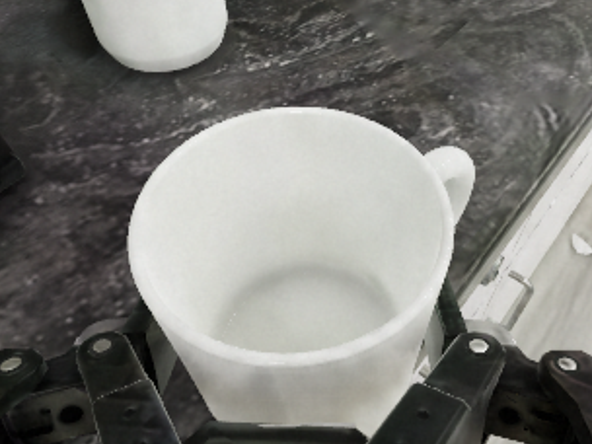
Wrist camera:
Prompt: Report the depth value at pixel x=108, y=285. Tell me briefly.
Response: The camera sees pixel x=108, y=285 at a depth of 22.4 centimetres.

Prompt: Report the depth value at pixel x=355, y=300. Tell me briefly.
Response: The camera sees pixel x=355, y=300 at a depth of 20.3 centimetres.

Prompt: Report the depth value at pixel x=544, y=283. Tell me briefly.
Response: The camera sees pixel x=544, y=283 at a depth of 117.9 centimetres.

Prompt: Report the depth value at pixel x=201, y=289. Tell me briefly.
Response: The camera sees pixel x=201, y=289 at a depth of 17.7 centimetres.

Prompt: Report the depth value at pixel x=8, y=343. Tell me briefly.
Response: The camera sees pixel x=8, y=343 at a depth of 21.2 centimetres.

